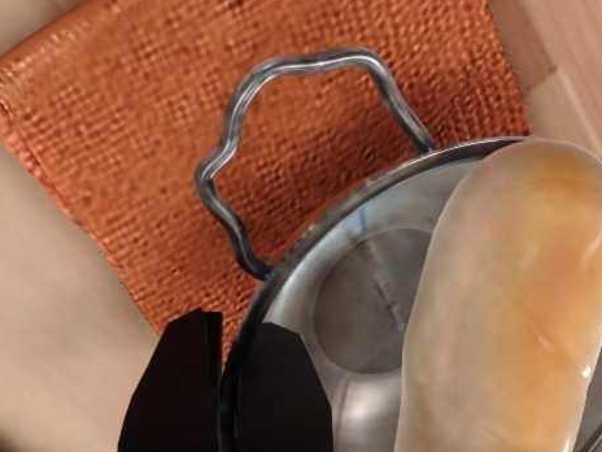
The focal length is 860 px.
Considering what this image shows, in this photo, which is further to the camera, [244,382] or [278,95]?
[278,95]

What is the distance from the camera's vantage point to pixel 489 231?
134 millimetres

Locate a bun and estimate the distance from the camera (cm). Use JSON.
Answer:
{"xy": [542, 231], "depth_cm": 13.2}

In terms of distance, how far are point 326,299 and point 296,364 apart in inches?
1.57

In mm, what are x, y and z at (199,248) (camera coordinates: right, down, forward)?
(-23, 5, 196)

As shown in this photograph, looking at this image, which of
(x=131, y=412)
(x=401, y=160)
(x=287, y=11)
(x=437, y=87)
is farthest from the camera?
(x=437, y=87)

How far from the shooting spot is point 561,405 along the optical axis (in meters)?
0.142

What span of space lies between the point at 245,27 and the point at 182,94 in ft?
0.062

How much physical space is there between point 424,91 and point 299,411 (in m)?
0.094

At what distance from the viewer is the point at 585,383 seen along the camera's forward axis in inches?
5.73

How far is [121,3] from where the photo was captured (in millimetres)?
165

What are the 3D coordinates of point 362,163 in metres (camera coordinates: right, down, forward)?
(0.014, -0.015, 0.203)

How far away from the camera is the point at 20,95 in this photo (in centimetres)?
16.4

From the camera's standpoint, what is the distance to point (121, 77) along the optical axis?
0.561ft

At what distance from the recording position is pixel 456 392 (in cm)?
14.1

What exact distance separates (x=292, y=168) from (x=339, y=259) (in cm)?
2.6

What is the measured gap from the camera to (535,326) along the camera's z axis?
0.136 m
